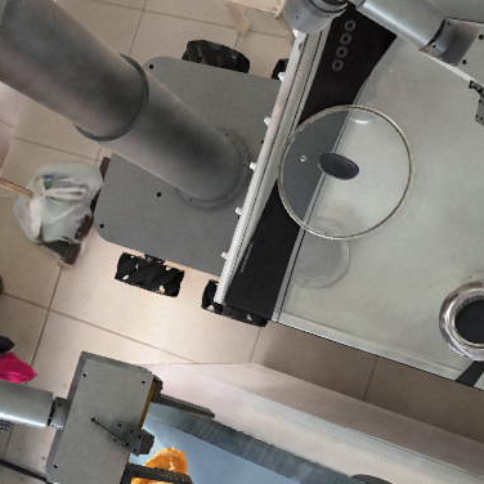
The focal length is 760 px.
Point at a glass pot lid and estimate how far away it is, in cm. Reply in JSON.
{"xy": [339, 174], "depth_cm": 109.6}
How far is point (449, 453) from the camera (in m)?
1.446
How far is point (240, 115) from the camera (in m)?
1.835
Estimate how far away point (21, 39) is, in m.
0.975
